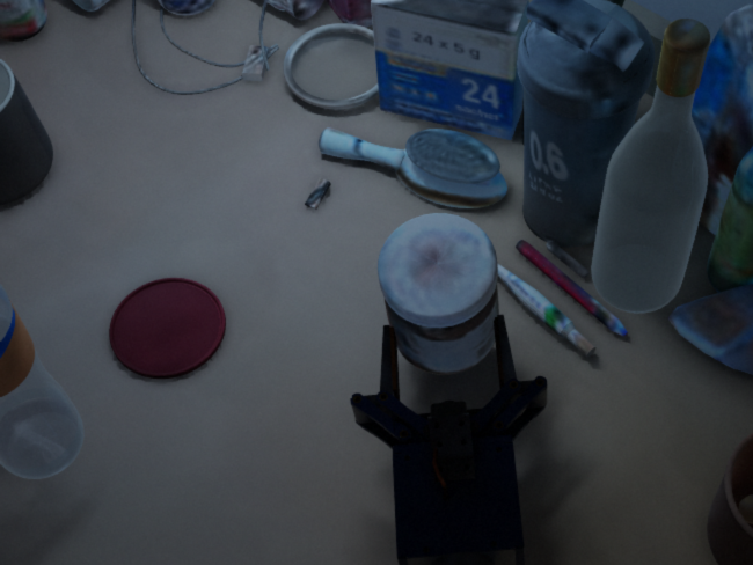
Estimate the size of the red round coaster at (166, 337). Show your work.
True span ≈ 9.3 cm
Opposite edges: (110, 328), (225, 328)
Apparent span = 225 - 110 = 115 px
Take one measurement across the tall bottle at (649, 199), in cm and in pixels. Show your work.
True span ≈ 7.2 cm
Opposite edges: (603, 190), (701, 210)
Apparent span = sqrt((701 - 603)^2 + (210 - 190)^2) = 100 px
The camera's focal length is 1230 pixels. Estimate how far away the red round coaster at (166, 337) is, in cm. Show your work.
Depth = focal length * true span / apparent span = 1230 * 9.3 / 115 = 99.5 cm
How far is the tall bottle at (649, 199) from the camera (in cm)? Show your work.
Depth = focal length * true span / apparent span = 1230 * 7.2 / 100 = 88.6 cm
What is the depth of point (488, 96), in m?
1.042
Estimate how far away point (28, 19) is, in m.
1.133
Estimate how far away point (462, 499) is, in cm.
80.3
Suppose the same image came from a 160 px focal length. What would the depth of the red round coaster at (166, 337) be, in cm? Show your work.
Depth = focal length * true span / apparent span = 160 * 9.3 / 115 = 12.9 cm
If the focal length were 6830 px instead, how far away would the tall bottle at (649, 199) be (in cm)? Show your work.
Depth = focal length * true span / apparent span = 6830 * 7.2 / 100 = 491.8 cm
